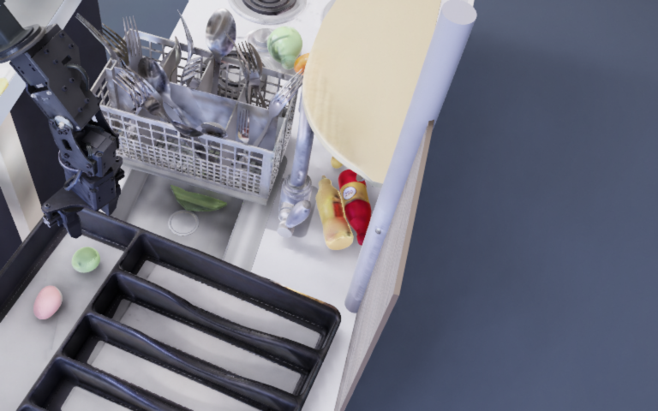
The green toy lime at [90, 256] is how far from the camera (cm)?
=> 89.4 cm
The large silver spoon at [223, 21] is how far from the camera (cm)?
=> 96.3 cm
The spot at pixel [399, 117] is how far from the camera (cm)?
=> 81.7 cm
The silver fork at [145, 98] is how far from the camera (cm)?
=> 89.7 cm
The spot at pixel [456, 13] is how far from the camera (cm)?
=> 54.6 cm
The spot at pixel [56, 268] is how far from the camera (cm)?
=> 91.4 cm
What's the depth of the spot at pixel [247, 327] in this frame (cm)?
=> 88.4 cm
